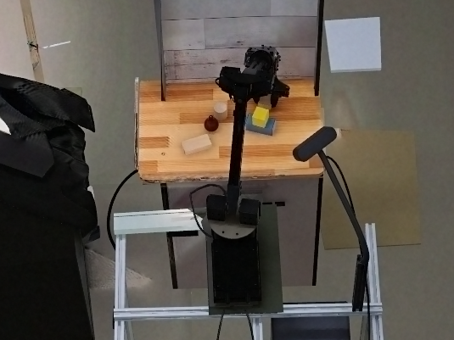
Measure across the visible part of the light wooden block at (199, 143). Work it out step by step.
Real size ≈ 6.3 cm
Edges: (182, 149), (210, 140)
Apparent size = √((210 - 182)² + (149 - 140)²) = 29 px
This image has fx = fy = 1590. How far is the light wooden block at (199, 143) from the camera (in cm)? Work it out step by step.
Depth = focal length × real size / apparent size = 1590 × 6.3 / 29 = 345.4 cm
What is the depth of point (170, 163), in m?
3.416
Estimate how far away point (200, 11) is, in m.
3.294
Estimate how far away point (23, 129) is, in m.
3.477
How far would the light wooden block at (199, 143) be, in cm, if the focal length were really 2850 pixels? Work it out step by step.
Depth = focal length × real size / apparent size = 2850 × 6.3 / 29 = 619.1 cm
